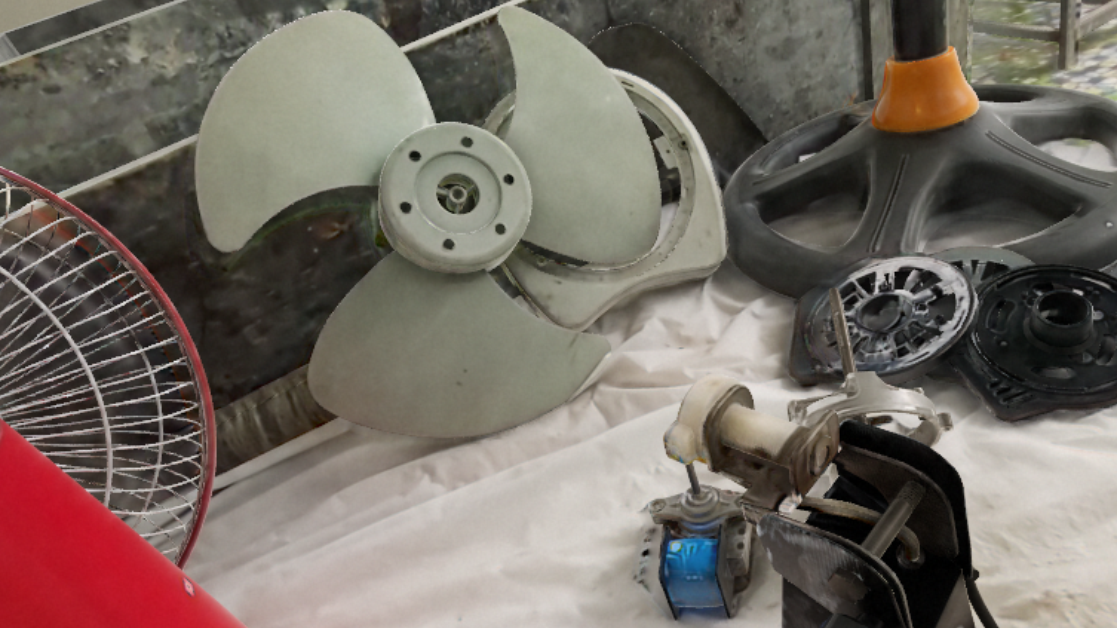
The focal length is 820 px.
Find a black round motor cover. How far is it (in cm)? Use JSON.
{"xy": [1095, 340], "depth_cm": 53.9}
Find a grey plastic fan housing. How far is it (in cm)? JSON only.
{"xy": [674, 262], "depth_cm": 72.1}
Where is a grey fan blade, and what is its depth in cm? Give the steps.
Position in the image: (568, 126)
Edge pixels: (425, 90), (434, 437)
Size in the image = sqrt((434 - 425)^2 + (437 - 90)^2) = 347 px
Physical size ≈ 28.0 cm
Depth = focal length * physical size / size in the image = 820 * 28.0 / 347 = 66.2 cm
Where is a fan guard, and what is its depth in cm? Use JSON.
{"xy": [202, 392], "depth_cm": 54.3}
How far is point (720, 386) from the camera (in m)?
0.306
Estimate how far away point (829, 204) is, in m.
0.787
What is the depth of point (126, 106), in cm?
107.3
